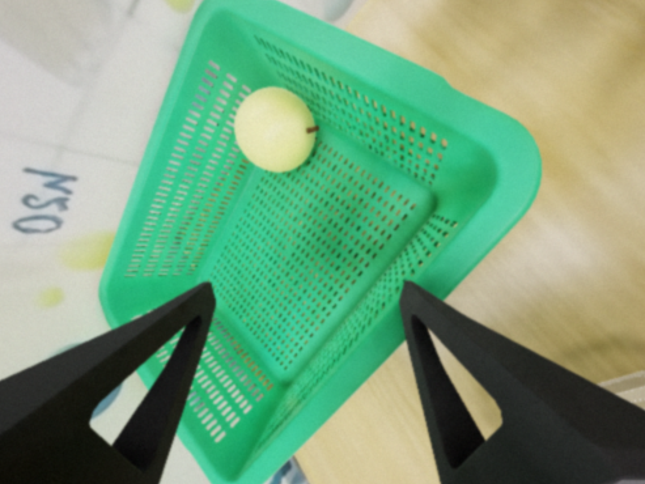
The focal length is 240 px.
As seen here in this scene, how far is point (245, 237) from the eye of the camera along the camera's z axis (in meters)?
0.311

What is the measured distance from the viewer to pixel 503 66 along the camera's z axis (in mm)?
199

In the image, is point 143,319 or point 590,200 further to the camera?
point 590,200

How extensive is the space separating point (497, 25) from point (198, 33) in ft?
0.785

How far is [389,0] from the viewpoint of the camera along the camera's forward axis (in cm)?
23.3

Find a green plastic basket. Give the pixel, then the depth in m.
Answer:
(496, 158), 0.115 m

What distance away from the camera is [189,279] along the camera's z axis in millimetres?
340

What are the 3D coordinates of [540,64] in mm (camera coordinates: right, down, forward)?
(167, -135, 189)

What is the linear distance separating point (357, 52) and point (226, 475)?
333 mm

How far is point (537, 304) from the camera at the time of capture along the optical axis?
0.196 metres

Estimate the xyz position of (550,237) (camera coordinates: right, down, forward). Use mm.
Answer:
(177, -3, 191)

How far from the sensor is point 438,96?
0.124 m

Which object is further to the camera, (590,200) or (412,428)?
(412,428)

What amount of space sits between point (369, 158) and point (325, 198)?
60 millimetres

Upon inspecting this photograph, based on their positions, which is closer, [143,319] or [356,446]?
[143,319]

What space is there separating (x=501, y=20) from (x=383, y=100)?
154 mm

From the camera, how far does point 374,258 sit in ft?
0.795

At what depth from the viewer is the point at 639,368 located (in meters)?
0.174
